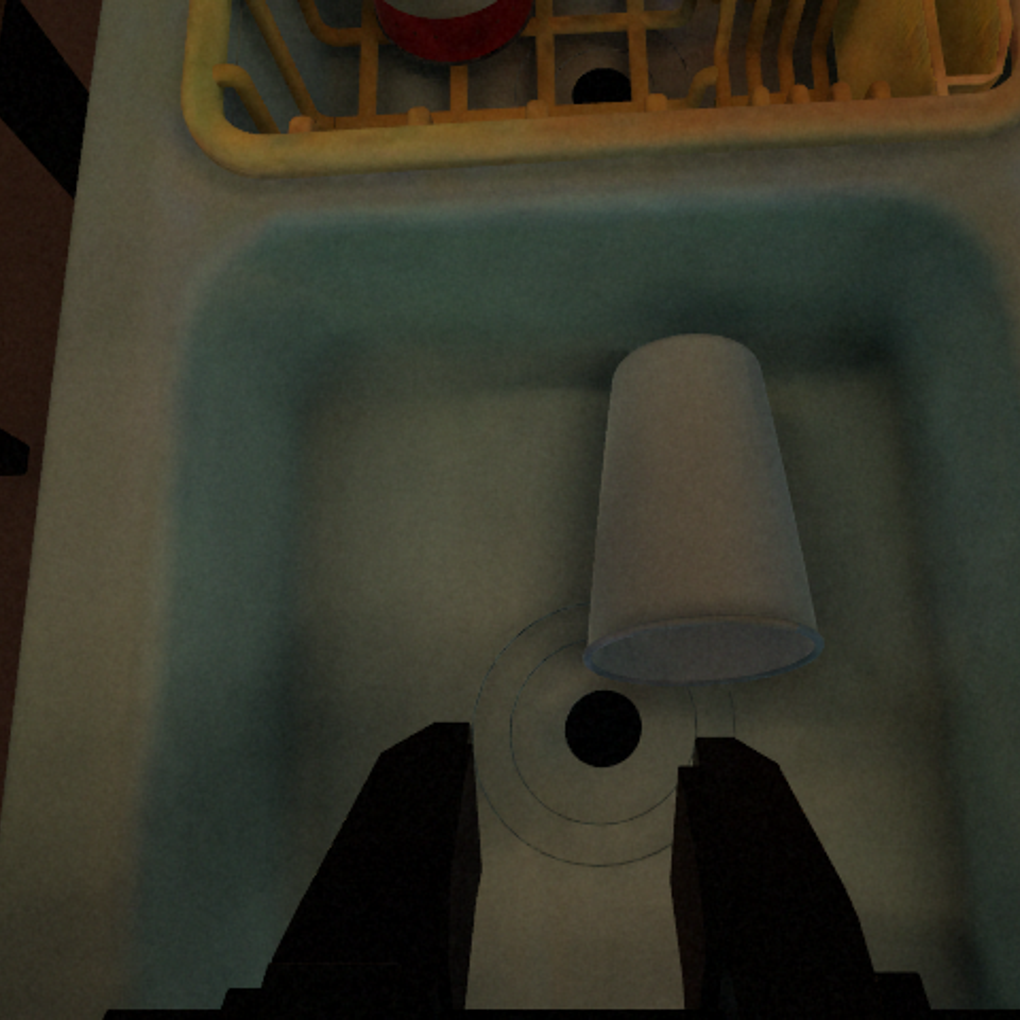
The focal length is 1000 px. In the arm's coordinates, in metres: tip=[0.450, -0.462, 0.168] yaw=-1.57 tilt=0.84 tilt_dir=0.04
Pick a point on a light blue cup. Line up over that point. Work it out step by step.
Light blue cup: at (708, 581)
Going straight down, the gripper lands at: (592, 797)
Gap right in the picture: about 0.023 m
Gap up in the picture: about 0.040 m
Picture right, in the arm's axes = (cos(yaw), sin(yaw)) = (cos(-1.57), sin(-1.57)) = (0.001, -1.000)
Picture up, in the arm's axes = (-sin(yaw), cos(yaw)) = (1.000, 0.001)
Move = gap right * picture right + gap up * picture up = 0.023 * (0.001, -1.000) + 0.040 * (1.000, 0.001) = (0.040, -0.023) m
New position = tip + move = (0.450, -0.462) + (0.040, -0.023) = (0.490, -0.485) m
Length of the move = sqrt(0.040^2 + (-0.023)^2) = 0.046 m
Already lined up (within 0.02 m)? 0.046 >= 0.02, so no
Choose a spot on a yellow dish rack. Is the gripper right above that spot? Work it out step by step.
Yellow dish rack: at (957, 52)
Going straight down, the gripper lands at: (592, 797)
Gap right in the picture: about 0.084 m
Gap up in the picture: about 0.163 m
Picture right, in the arm's axes = (cos(yaw), sin(yaw)) = (cos(-1.57), sin(-1.57)) = (0.001, -1.000)
Picture up, in the arm's axes = (-sin(yaw), cos(yaw)) = (1.000, 0.001)
Move = gap right * picture right + gap up * picture up = 0.084 * (0.001, -1.000) + 0.163 * (1.000, 0.001) = (0.163, -0.084) m
New position = tip + move = (0.450, -0.462) + (0.163, -0.084) = (0.613, -0.546) m
Length of the move = sqrt(0.163^2 + (-0.084)^2) = 0.183 m
Lined up (within 0.02 m)? 0.183 >= 0.02, so no
